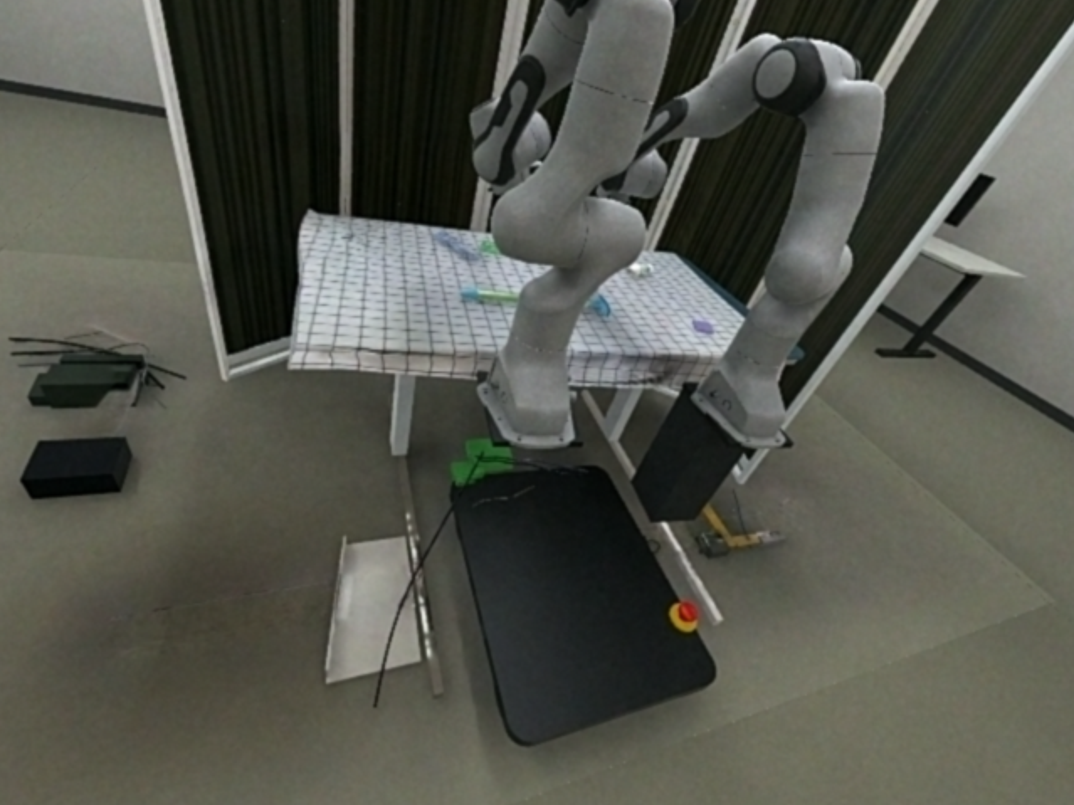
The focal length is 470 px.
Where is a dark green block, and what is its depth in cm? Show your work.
Position in the image: (113, 384)
Endpoints: (88, 354), (88, 407)
Size in the image = 407 - 354 = 53 px
Actual size ≈ 17.9 cm
Distance = focal length * actual size / size in the image = 470 * 17.9 / 53 = 158.7 cm
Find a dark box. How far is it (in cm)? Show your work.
Position in the image: (73, 461)
Endpoints: (74, 438), (78, 495)
Size in the image = sqrt((78 - 74)^2 + (495 - 438)^2) = 57 px
Actual size ≈ 16.5 cm
Distance = focal length * actual size / size in the image = 470 * 16.5 / 57 = 136.1 cm
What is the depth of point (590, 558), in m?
1.342
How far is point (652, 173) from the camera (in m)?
1.116
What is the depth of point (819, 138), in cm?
78.4
